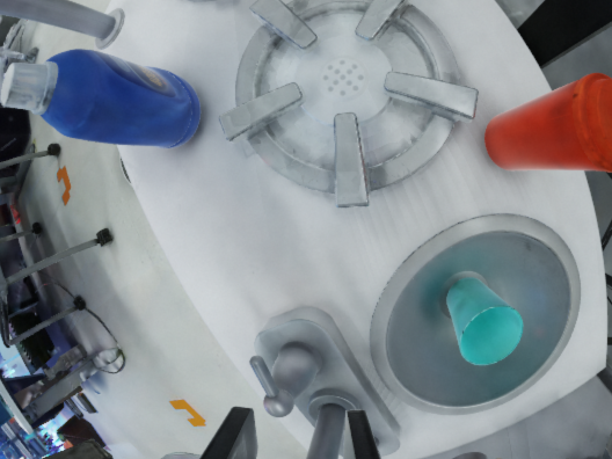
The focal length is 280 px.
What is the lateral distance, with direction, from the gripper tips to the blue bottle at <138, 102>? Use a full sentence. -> The left-right offset of the blue bottle at <138, 102> with respect to the end effector is 8.5 cm left.
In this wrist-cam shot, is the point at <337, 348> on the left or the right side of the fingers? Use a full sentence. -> Aligning the TCP with the point at <337, 348> requires a shift to the right.
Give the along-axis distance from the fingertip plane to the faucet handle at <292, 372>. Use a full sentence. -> The axial distance from the jaws to the faucet handle at <292, 372> is 6.7 cm.
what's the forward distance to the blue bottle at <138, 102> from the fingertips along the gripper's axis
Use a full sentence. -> The approach depth from the fingertips to the blue bottle at <138, 102> is about 2.3 cm.
